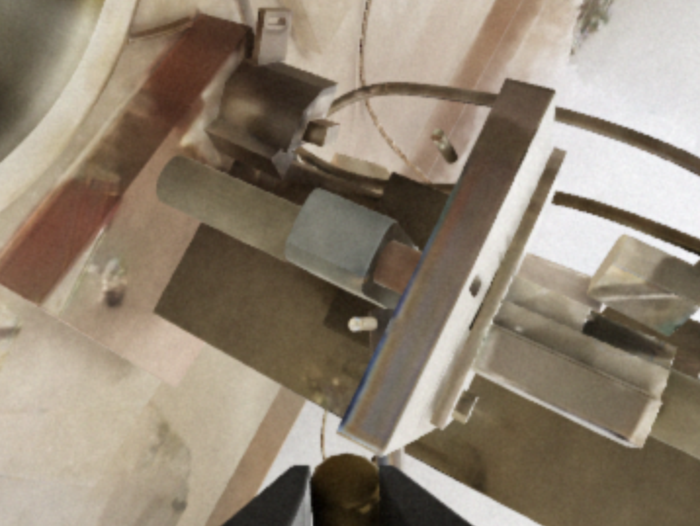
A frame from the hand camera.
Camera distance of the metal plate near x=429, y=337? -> 25.5 cm or so.
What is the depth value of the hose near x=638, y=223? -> Somewhere near 44.2 cm.
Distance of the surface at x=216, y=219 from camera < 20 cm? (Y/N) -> N
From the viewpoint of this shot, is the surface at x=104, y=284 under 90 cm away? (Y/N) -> Y
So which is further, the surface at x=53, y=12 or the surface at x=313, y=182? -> I'd go with the surface at x=313, y=182.
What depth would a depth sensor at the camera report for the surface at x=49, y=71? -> Somewhere near 46.5 cm.
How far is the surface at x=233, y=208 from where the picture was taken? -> It's about 49.3 cm away.
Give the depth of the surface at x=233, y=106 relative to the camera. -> 54.5 cm, roughly.
